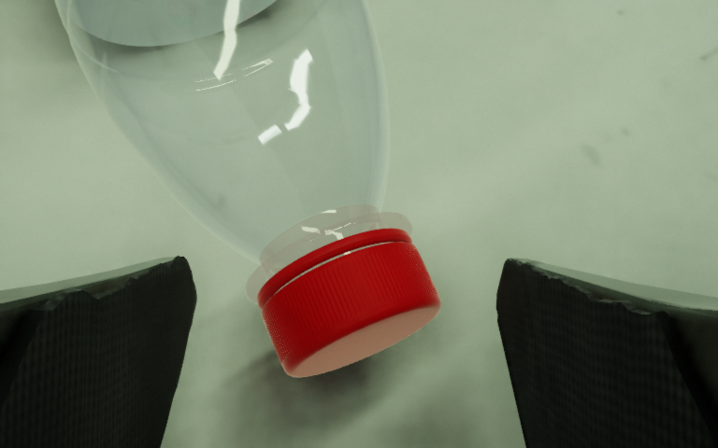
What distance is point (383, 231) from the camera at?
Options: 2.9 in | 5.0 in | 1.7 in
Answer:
5.0 in
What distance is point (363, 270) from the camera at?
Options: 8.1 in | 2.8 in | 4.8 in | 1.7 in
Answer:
4.8 in
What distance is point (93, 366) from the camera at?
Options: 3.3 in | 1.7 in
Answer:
3.3 in
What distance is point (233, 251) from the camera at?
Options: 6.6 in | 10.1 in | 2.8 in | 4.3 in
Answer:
6.6 in
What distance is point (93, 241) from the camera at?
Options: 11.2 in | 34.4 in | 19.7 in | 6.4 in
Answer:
6.4 in
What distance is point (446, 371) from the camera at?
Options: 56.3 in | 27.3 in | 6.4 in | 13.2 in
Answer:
6.4 in
